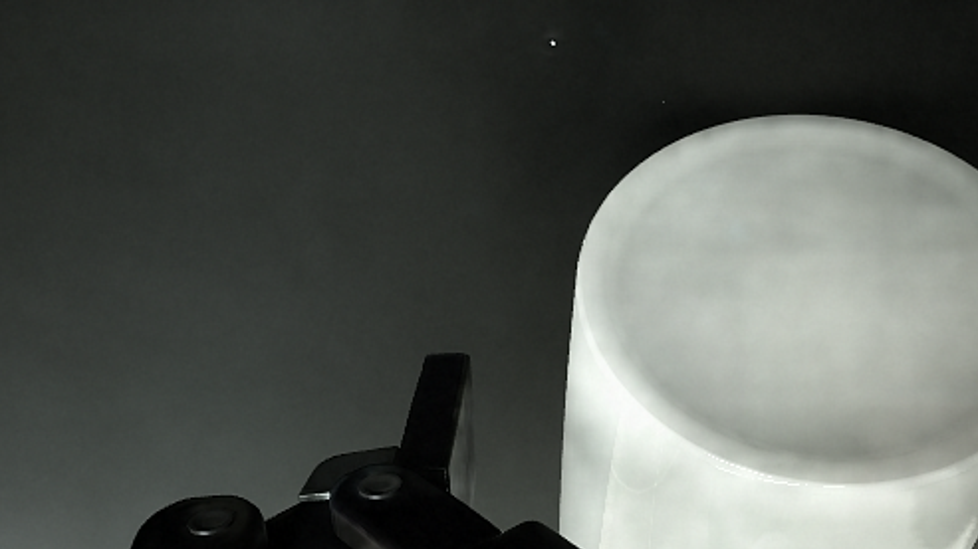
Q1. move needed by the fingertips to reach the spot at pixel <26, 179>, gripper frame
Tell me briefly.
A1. Estimate: 126 millimeters left, 26 millimeters up and 22 millimeters forward.

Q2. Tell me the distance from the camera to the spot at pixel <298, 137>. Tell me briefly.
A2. Depth: 170 millimeters.

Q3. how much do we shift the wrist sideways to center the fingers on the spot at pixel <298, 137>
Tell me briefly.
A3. 74 millimeters left.

